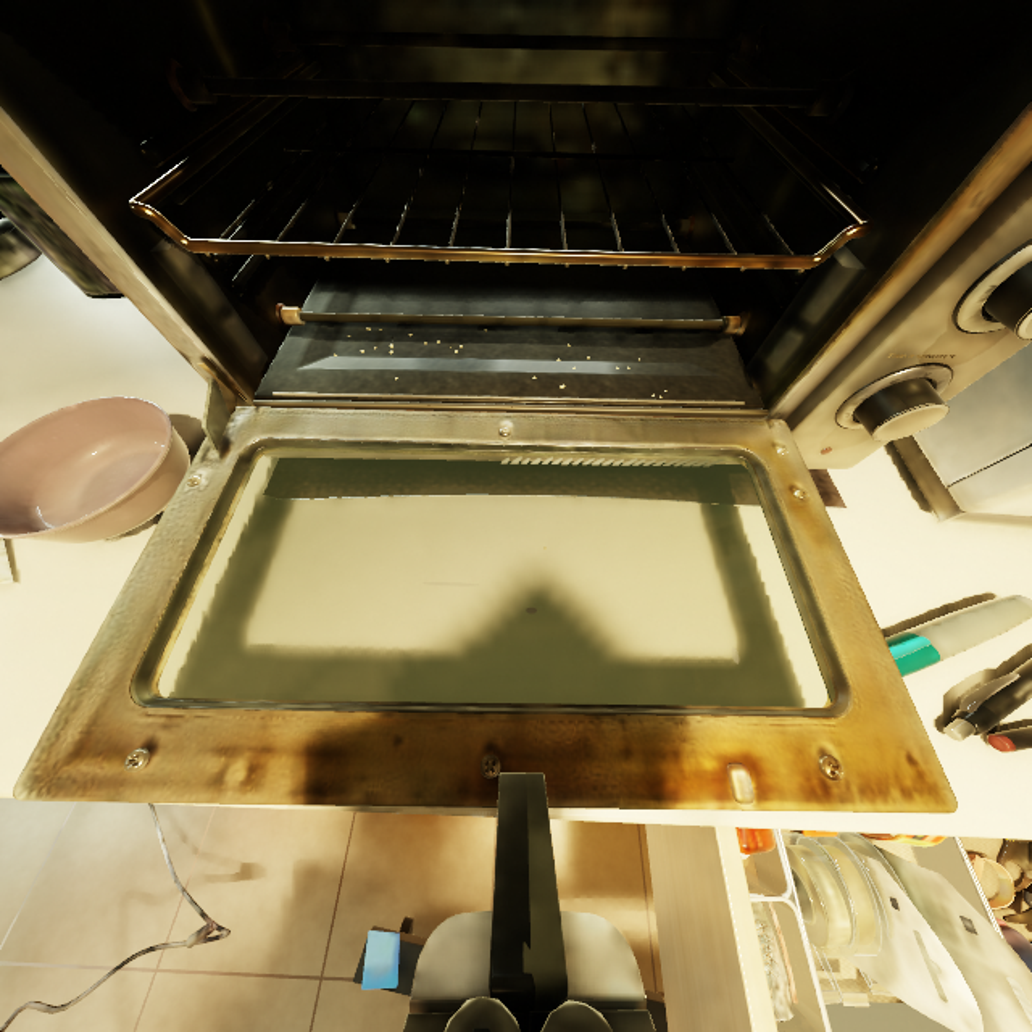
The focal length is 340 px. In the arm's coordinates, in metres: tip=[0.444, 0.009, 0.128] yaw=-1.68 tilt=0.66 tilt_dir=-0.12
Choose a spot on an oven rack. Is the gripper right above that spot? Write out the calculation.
Oven rack: at (853, 215)
Where the gripper would land: (519, 773)
Offset right in the image ≈ 0.144 m
Offset up in the image ≈ 0.209 m
Image right, in the arm's axes = (cos(yaw), sin(yaw)) = (cos(-1.68), sin(-1.68)) = (-0.109, -0.994)
Image up, in the arm's axes = (-sin(yaw), cos(yaw)) = (0.994, -0.109)
Move = offset right * image right + offset up * image up = 0.144 * (-0.109, -0.994) + 0.209 * (0.994, -0.109) = (0.192, -0.166) m
New position = tip + move = (0.444, 0.009) + (0.192, -0.166) = (0.636, -0.157) m
Distance to move = sqrt(0.192^2 + (-0.166)^2) = 0.254 m
Lined up (within 0.02 m)? 0.254 >= 0.02, so no
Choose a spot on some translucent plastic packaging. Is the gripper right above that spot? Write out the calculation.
Translucent plastic packaging: at (936, 974)
Where the gripper would land: (519, 773)
Offset right in the image ≈ 0.280 m
Offset up in the image ≈ -0.133 m
Image right, in the arm's axes = (cos(yaw), sin(yaw)) = (cos(-1.68), sin(-1.68)) = (-0.109, -0.994)
Image up, in the arm's axes = (-sin(yaw), cos(yaw)) = (0.994, -0.109)
Move = offset right * image right + offset up * image up = 0.280 * (-0.109, -0.994) + (-0.133) * (0.994, -0.109) = (-0.163, -0.264) m
New position = tip + move = (0.444, 0.009) + (-0.163, -0.264) = (0.281, -0.255) m
Distance to move = sqrt((-0.163)^2 + (-0.264)^2) = 0.310 m
Lined up (within 0.02 m)? 0.310 >= 0.02, so no
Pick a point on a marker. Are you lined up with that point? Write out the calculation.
Marker: at (971, 620)
Where the gripper would land: (519, 773)
Offset right in the image ≈ 0.271 m
Offset up in the image ≈ 0.068 m
Image right, in the arm's axes = (cos(yaw), sin(yaw)) = (cos(-1.68), sin(-1.68)) = (-0.109, -0.994)
Image up, in the arm's axes = (-sin(yaw), cos(yaw)) = (0.994, -0.109)
Move = offset right * image right + offset up * image up = 0.271 * (-0.109, -0.994) + 0.068 * (0.994, -0.109) = (0.038, -0.277) m
New position = tip + move = (0.444, 0.009) + (0.038, -0.277) = (0.482, -0.268) m
Distance to move = sqrt(0.038^2 + (-0.277)^2) = 0.280 m
Lined up (within 0.02 m)? 0.280 >= 0.02, so no
